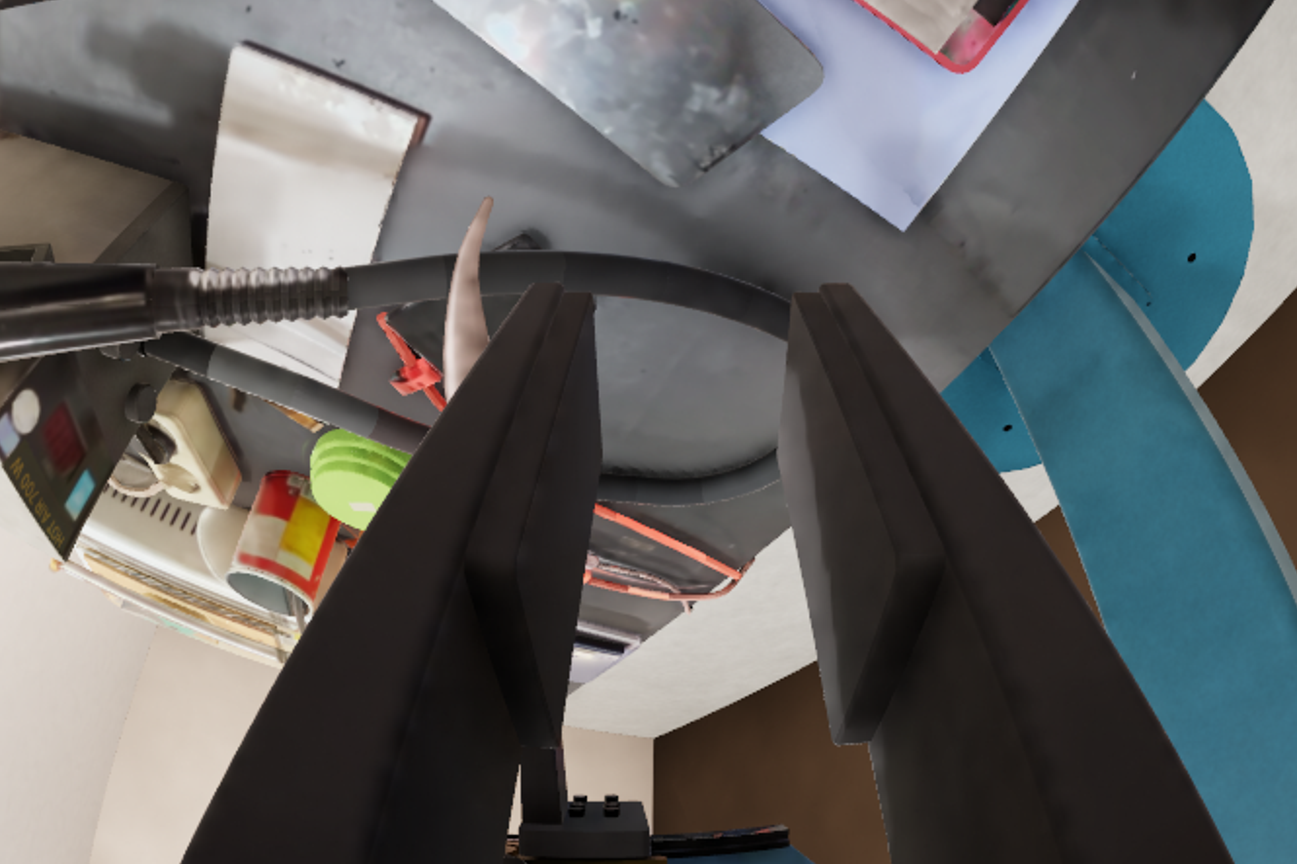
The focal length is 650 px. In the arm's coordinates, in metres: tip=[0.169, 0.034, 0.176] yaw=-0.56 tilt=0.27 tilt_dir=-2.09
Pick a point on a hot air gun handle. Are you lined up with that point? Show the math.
Hot air gun handle: pixel (43, 305)
Going straight down, the gripper lands at: (674, 21)
Error right in the picture ~ -0.192 m
Error up in the picture ~ -0.026 m
Picture right, in the arm's axes = (cos(yaw), sin(yaw)) = (cos(-0.56), sin(-0.56)) = (0.847, -0.531)
Picture up, in the arm's axes = (-sin(yaw), cos(yaw)) = (0.531, 0.847)
Move = error right * picture right + error up * picture up = -0.192 * (0.847, -0.531) + (-0.026) * (0.531, 0.847) = (-0.176, 0.080) m
Target = tip + move = (0.169, 0.034) + (-0.176, 0.080) = (-0.007, 0.114) m
Distance to move = sqrt((-0.176)**2 + 0.080**2) = 0.193 m
Lined up (within 0.02 m)? 0.193 >= 0.02, so no
